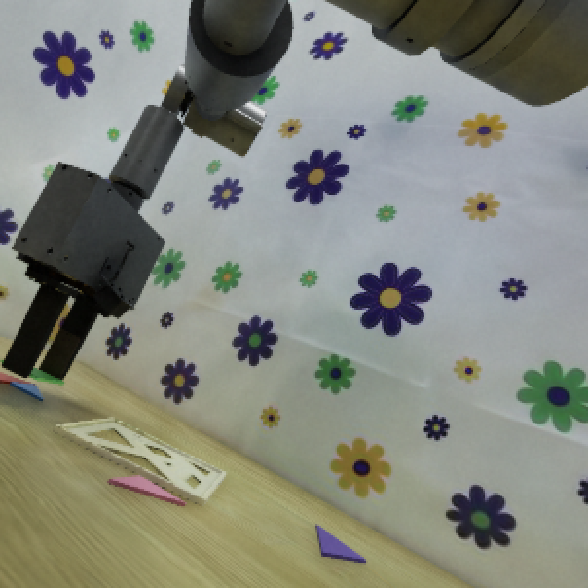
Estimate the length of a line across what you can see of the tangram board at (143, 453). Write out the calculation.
Physical span ≈ 13.1 cm
Opposite edges: (80, 422), (216, 490)
Span in the image = √((216 − 80)² + (490 − 422)²) = 152 px
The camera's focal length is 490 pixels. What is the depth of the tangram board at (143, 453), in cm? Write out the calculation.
Depth = focal length × physical span ÷ span in the image = 490 × 13.1 ÷ 152 = 42.2 cm
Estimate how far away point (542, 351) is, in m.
0.54
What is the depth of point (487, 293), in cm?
58.1
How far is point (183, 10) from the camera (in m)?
0.90
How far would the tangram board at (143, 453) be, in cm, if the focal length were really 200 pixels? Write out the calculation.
Depth = focal length × physical span ÷ span in the image = 200 × 13.1 ÷ 152 = 17.2 cm
